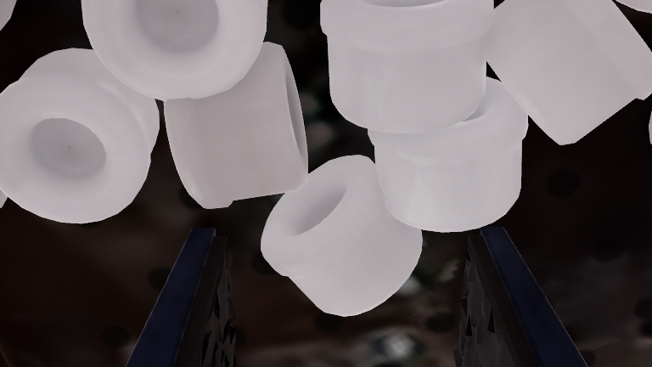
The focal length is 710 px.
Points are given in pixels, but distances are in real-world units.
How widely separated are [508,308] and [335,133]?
43 mm

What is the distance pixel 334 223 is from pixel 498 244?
0.98 inches

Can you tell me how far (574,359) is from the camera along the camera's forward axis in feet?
0.270

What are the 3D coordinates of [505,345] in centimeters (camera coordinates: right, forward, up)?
(2.2, 8.8, -2.0)

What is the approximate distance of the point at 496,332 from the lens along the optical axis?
3.67 inches

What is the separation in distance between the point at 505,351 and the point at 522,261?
0.061 ft

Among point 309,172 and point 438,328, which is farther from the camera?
point 438,328

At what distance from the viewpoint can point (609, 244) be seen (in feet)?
0.439

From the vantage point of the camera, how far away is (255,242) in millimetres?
133

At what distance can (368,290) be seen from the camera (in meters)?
0.112

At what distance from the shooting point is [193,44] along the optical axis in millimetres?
98

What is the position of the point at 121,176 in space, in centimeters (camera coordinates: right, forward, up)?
(-3.0, 10.5, 0.1)

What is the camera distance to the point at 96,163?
10.9cm

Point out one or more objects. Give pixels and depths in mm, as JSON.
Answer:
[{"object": "white plastic cap", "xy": [327, 239], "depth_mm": 106}]

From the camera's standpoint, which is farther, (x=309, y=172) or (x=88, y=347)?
(x=88, y=347)

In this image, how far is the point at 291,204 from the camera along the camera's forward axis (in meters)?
0.122

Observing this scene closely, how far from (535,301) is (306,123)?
1.88 inches
